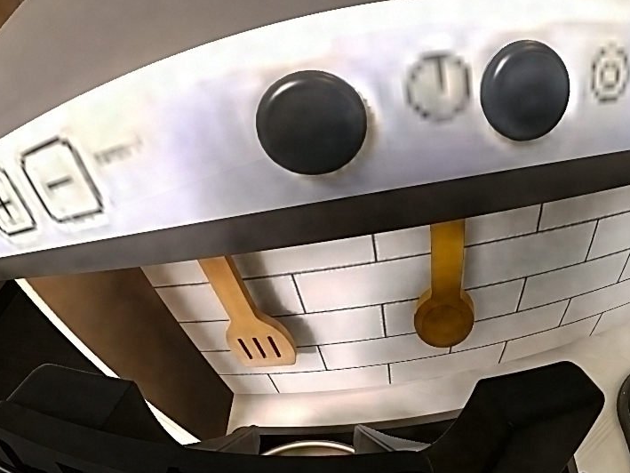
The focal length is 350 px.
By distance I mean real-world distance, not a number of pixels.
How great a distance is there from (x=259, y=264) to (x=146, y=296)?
8.1cm

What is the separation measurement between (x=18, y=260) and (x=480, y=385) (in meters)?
0.092

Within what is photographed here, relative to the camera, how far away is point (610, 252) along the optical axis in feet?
0.625

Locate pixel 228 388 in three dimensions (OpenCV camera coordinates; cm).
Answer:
(-7.8, 14.2, 30.0)

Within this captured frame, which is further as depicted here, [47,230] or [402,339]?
[402,339]

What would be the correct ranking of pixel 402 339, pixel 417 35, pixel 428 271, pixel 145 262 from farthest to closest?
pixel 402 339 > pixel 428 271 > pixel 145 262 > pixel 417 35

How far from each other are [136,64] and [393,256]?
0.174 meters

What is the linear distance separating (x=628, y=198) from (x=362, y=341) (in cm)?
20.9

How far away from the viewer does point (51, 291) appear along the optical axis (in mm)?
134

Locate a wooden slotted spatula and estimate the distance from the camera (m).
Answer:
[277, 349], 0.223 m

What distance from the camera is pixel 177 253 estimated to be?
0.054m

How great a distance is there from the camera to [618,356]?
0.744 ft

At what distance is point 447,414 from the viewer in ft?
0.809

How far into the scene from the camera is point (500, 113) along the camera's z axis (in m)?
0.035

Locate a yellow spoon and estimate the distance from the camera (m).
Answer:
(435,321), 0.196 m

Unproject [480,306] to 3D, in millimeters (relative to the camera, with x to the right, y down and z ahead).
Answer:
(113, 49, 221)

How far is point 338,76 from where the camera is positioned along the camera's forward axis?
1.43 inches

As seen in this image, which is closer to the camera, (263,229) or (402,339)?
(263,229)

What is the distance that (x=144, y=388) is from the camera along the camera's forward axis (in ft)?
0.616
